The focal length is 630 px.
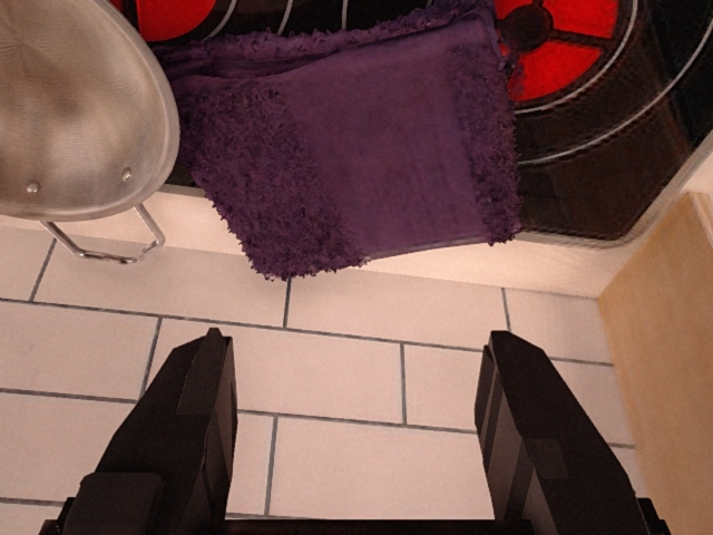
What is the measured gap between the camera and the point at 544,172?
0.230 meters

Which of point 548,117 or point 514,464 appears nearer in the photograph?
point 514,464

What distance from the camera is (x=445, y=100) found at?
0.181m

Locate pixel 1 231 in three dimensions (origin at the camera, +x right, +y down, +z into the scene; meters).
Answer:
(-0.148, -0.015, 0.263)

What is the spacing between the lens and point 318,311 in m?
0.267

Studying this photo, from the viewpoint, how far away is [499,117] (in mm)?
185

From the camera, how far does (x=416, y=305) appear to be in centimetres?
27.8

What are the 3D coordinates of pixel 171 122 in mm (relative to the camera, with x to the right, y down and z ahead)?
(-53, -41, 179)

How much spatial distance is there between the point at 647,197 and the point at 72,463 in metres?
0.228

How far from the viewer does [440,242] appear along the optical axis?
0.231 meters

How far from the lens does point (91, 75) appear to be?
199mm

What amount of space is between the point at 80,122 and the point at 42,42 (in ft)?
0.093

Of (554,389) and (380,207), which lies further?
(380,207)

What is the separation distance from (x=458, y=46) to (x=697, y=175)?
0.125 meters

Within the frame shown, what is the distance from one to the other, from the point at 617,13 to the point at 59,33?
0.536ft

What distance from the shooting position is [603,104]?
0.206 meters

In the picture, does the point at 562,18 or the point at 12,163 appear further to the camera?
the point at 12,163

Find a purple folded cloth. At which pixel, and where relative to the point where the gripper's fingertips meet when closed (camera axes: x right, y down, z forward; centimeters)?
[287,123], offset (-2.1, -6.5, 5.4)
